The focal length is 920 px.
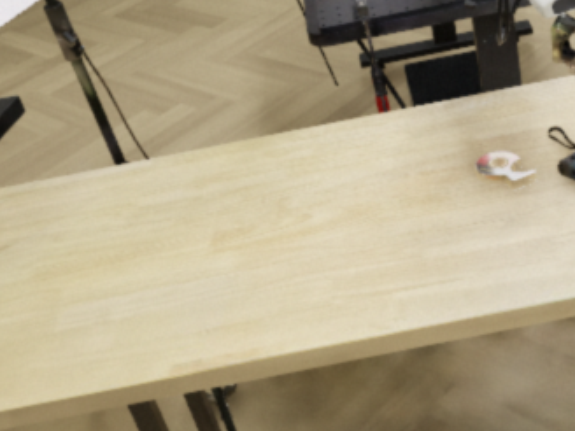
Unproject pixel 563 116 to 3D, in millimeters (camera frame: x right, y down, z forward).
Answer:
(414, -149, 1349)

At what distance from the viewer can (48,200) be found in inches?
58.26

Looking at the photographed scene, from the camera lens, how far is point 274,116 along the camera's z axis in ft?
9.743

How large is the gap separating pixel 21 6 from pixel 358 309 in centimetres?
67.8

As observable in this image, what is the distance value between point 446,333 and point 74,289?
20.18 inches

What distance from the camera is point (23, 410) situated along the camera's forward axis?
1.112 m

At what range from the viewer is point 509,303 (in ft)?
3.456

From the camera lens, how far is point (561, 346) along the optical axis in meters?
1.891

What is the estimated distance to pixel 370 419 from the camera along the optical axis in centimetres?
185.9

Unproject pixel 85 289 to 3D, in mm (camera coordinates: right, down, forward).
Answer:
(-267, 99, 1266)

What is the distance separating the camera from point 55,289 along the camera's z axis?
4.206ft

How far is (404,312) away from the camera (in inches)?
42.67

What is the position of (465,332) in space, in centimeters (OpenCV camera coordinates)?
(20.7, 13.6, 106.2)

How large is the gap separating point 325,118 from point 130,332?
1802 mm

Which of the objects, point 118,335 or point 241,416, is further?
point 241,416

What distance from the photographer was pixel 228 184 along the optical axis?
1.401 meters

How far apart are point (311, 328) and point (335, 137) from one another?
43.3 centimetres

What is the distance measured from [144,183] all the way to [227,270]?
0.296m

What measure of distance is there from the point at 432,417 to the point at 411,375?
4.99 inches

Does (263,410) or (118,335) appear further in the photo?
(263,410)
